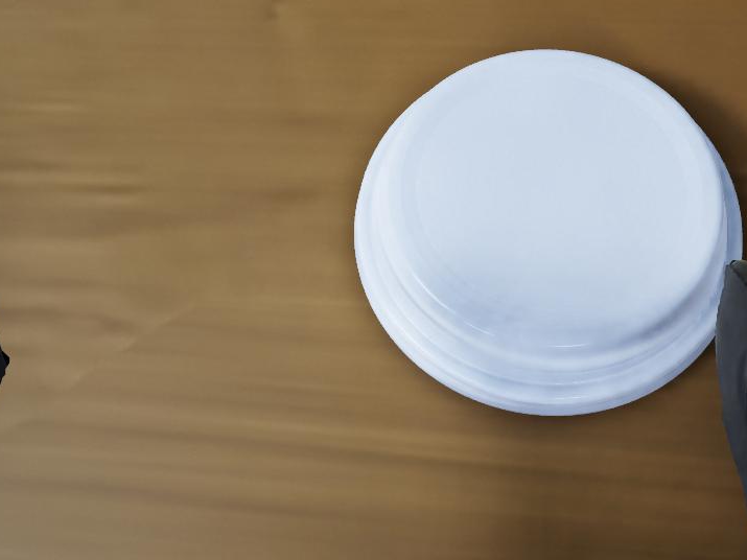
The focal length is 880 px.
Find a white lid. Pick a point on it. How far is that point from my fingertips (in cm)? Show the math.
Where the fingertips would meet: pixel (355, 303), depth ≈ 11.2 cm
White lid: pixel (546, 257), depth ≈ 16.7 cm
Forward = object depth - fingertip depth = 16.7 - 11.2 = 5.5 cm
Right of the fingertips ≈ 3.2 cm
Down from the fingertips ≈ 0.0 cm
Total distance = sqrt(forward^2 + right^2 + down^2) = sqrt(5.5^2 + 3.2^2 + 0.0^2) = 6.4 cm
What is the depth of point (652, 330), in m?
0.161
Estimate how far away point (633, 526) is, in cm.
15.9
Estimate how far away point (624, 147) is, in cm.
17.8
